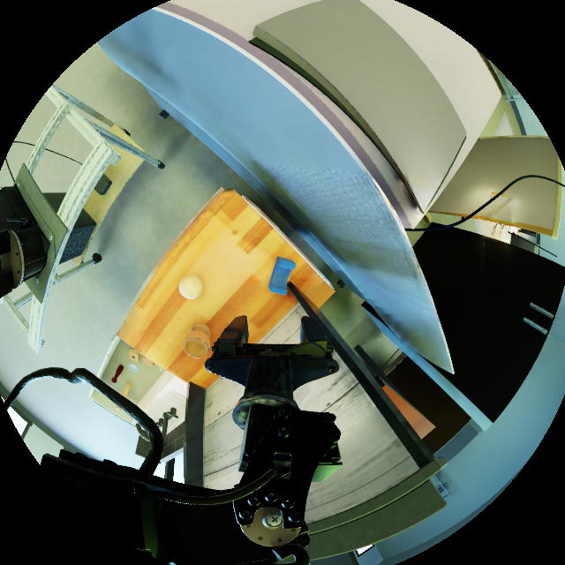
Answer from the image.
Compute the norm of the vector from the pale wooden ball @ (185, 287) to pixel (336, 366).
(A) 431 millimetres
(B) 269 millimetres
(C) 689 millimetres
(B)
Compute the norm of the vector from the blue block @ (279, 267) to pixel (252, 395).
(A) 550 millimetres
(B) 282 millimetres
(B)
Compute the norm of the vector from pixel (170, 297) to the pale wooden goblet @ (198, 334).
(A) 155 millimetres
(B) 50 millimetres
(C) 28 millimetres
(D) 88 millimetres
(D)
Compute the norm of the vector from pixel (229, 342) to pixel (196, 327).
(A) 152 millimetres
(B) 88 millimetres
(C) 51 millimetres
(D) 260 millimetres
(D)
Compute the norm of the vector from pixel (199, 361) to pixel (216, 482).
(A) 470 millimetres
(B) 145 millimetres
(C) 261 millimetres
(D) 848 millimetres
(C)
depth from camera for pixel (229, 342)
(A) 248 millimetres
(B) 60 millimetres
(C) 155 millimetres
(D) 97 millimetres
(C)
